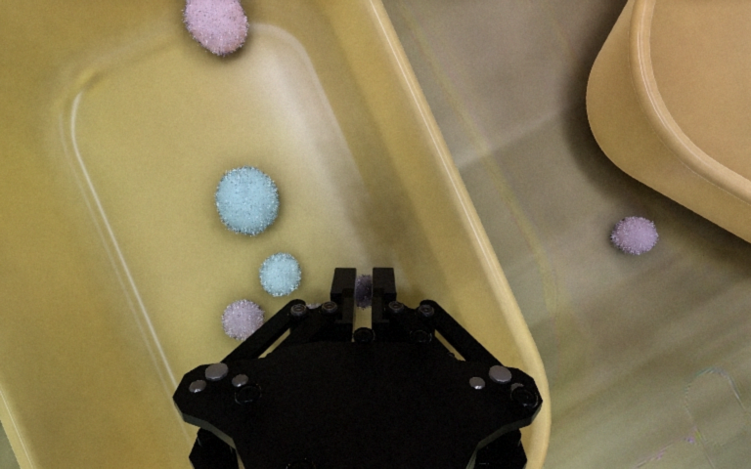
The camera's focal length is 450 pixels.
[request] Q: in the gripper's frame, how should the end effector translate to align with the small pink pom pom seen at (630, 236) in meters? Round it. Just the number. Count right and down as positive.
[reply] [+0.12, -0.01]
[request] What distance separates the large light blue pom pom seen at (235, 197) from the camera in meters? Round it. Just the number.
[reply] 0.18
[request] would 0.009 m of forward travel leave the gripper short of the small pink pom pom seen at (630, 236)
True or false?
[reply] True
[request] whats the distance gripper tips -> the pink pom pom seen at (208, 27)
Report lengths in meters. Round it. Just the number.
[reply] 0.12
[request] Is the small light blue pom pom seen at (275, 272) sitting left or right of the fingertips?
[reply] left
[request] wrist view, how much up or down to line the jaws with the large light blue pom pom seen at (235, 197) in meters? Round it. Just the number. Use signs: + is down.
[reply] -0.03
[request] how far ahead along the gripper direction is the small light blue pom pom seen at (275, 272)
Report lengths in meters. Round it. Just the number.
[reply] 0.01
